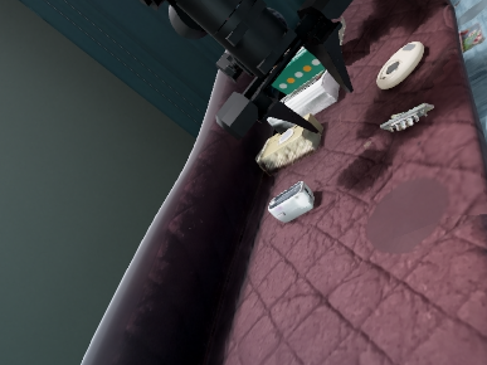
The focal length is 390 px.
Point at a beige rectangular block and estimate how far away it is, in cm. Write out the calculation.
Location: (297, 146)
Edges: (260, 166), (321, 126)
Span in the image = √((321 - 260)² + (166 - 126)²) = 73 px
Real span ≈ 11.6 cm
Depth = focal length × real span / span in the image = 390 × 11.6 / 73 = 62.0 cm
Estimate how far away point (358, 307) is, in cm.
33.0
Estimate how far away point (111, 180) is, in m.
1.660
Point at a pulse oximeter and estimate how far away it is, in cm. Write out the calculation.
Location: (300, 196)
Edges: (274, 215), (311, 191)
Span in the image = √((311 - 274)² + (215 - 191)²) = 44 px
Real span ≈ 5.6 cm
Depth = focal length × real span / span in the image = 390 × 5.6 / 44 = 49.6 cm
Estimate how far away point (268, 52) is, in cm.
38.4
